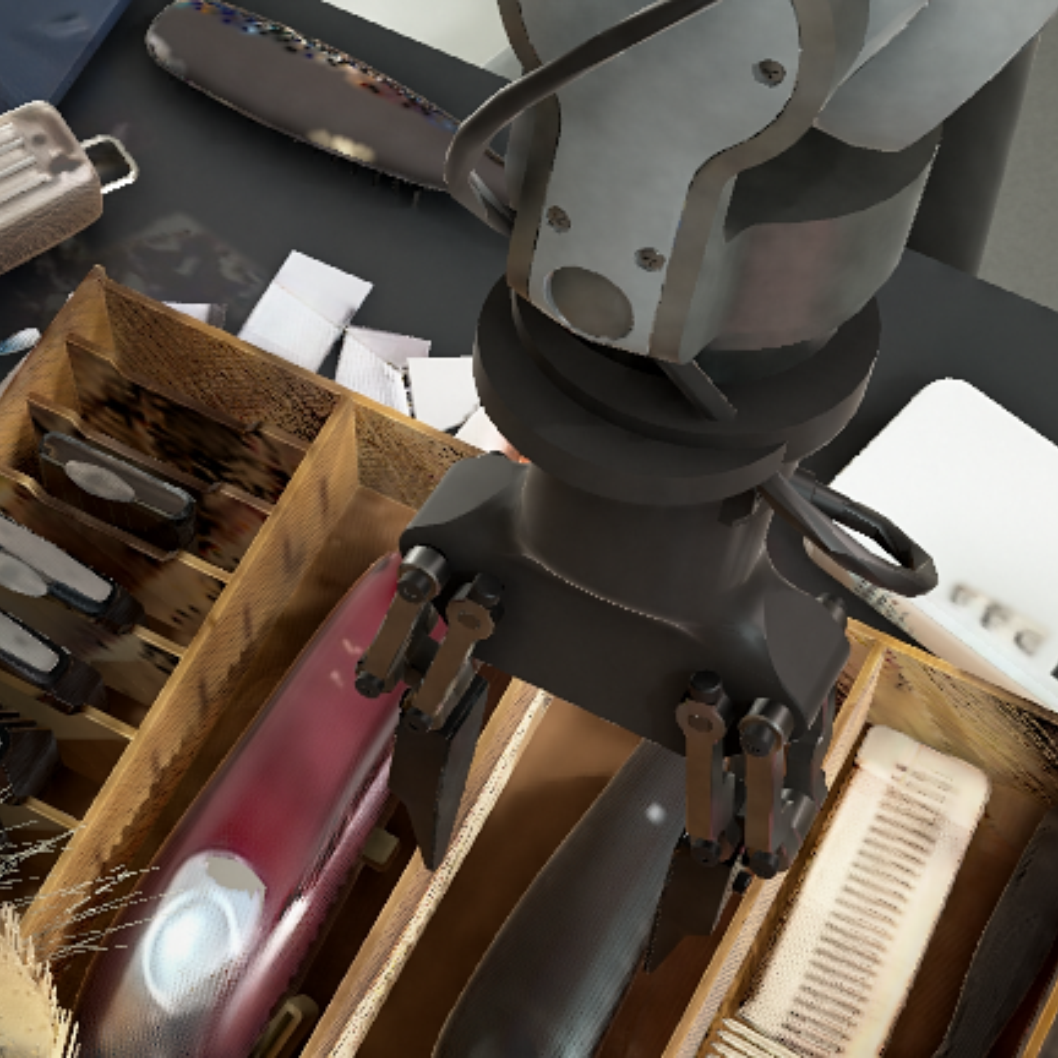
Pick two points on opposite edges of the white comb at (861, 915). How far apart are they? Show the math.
Actual span ≈ 3.8 cm
Edge pixels: (796, 883), (927, 949)
Span in the image = √((927 - 796)² + (949 - 883)²) = 147 px
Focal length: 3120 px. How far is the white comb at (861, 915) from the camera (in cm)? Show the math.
Depth = focal length × actual span / span in the image = 3120 × 3.8 / 147 = 80.7 cm
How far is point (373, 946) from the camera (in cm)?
77.5
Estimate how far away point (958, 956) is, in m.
0.816
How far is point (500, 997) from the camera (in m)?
0.774
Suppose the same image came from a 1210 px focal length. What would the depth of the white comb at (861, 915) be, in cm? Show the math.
Depth = focal length × actual span / span in the image = 1210 × 3.8 / 147 = 31.3 cm
